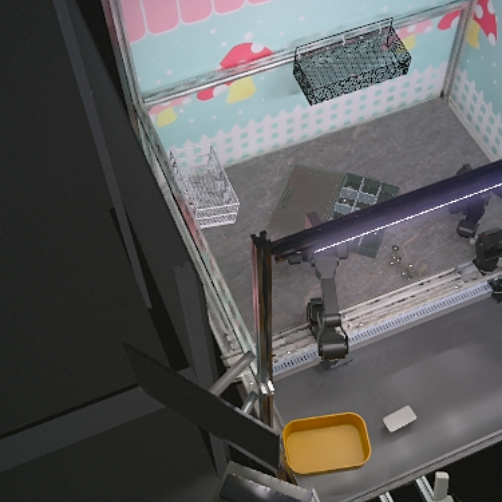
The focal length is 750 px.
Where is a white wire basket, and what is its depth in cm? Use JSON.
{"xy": [220, 174], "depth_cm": 225.0}
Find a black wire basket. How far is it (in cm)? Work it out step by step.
Position in the image: (402, 67)
Endpoints: (296, 79), (402, 43)
Apparent size = √((402 − 296)² + (79 − 43)²) = 112 px
Actual size ≈ 37.9 cm
Depth = focal length × actual size / apparent size = 750 × 37.9 / 112 = 253.8 cm
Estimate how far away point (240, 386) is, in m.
2.329
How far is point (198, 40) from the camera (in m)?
2.293
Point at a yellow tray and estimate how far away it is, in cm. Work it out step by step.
Position in the image: (309, 441)
Endpoints: (285, 450), (369, 438)
Apparent size = √((369 − 285)² + (450 − 438)²) = 85 px
Actual size ≈ 24.4 cm
Depth = focal length × actual size / apparent size = 750 × 24.4 / 85 = 215.3 cm
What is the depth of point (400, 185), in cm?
269.5
